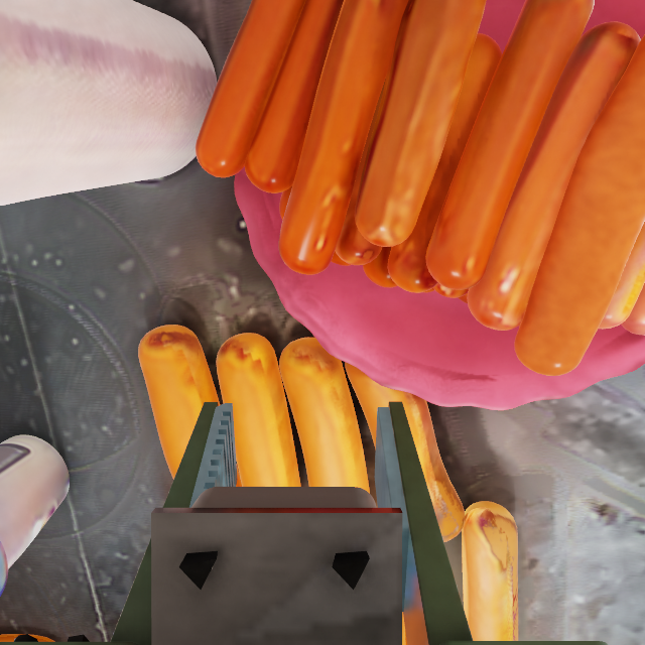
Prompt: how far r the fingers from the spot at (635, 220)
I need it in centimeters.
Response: The gap between the jaw tips and the spot at (635, 220) is about 14.9cm.

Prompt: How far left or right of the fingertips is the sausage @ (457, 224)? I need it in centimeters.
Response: The horizontal offset in the image from the tool tip to the sausage @ (457, 224) is 5.5cm right.

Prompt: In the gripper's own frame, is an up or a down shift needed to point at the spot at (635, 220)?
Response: To aim directly at the spot at (635, 220), the end effector must shift, in its own frame, up.

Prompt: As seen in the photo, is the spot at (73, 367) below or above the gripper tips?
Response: The spot at (73, 367) appears above the gripper tips in the photo.

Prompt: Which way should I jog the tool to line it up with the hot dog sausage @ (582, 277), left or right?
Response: The side of the gripper that the hot dog sausage @ (582, 277) is on is the right.

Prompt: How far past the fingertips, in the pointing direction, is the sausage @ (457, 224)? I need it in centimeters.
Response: Along the tool axis, the sausage @ (457, 224) sits beyond the tool tip by 9.8cm.

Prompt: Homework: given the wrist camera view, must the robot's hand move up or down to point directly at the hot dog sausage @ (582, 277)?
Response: To line up on the hot dog sausage @ (582, 277), the camera view shows the gripper should go up.

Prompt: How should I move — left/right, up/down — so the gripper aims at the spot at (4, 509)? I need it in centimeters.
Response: The horizontal and vertical correction to target the spot at (4, 509) is 15.4cm left and 12.5cm down.

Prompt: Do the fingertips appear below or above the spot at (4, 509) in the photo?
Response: In the photo, the fingertips are above the spot at (4, 509).

